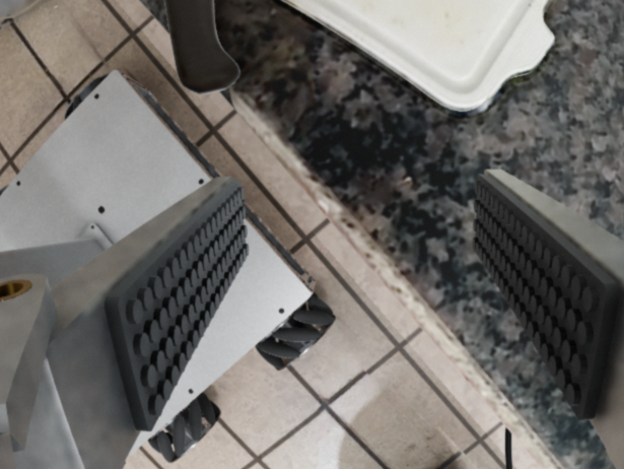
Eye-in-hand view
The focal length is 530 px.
(1) Give me the direct distance from the surface at column 58, row 362 to the large knife at column 193, row 72. Reply in plain English.
Solution: About 249 millimetres, straight-line.
(2) Need to know the nearer one: the surface at column 26, row 67 or the large knife at column 193, row 72. Reply in plain English.
Solution: Going with the large knife at column 193, row 72.
(3) The surface at column 288, row 143 or the surface at column 58, row 362, which one's closer? Reply in plain English.
Solution: Going with the surface at column 58, row 362.
